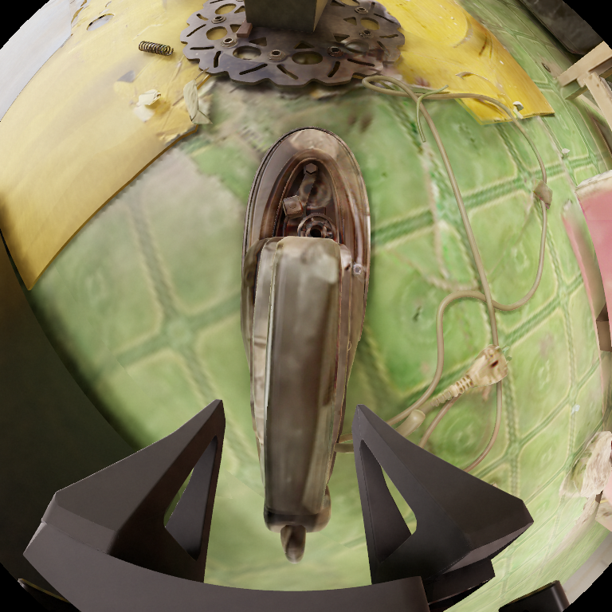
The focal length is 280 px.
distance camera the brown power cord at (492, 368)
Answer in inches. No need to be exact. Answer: 8 in
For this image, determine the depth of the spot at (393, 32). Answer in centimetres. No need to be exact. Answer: 21 cm
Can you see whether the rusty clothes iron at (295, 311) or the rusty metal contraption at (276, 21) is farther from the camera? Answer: the rusty metal contraption
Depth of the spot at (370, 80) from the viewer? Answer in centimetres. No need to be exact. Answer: 22 cm
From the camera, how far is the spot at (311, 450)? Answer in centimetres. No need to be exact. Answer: 10 cm
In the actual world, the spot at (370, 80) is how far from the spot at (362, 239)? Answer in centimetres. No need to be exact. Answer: 19 cm
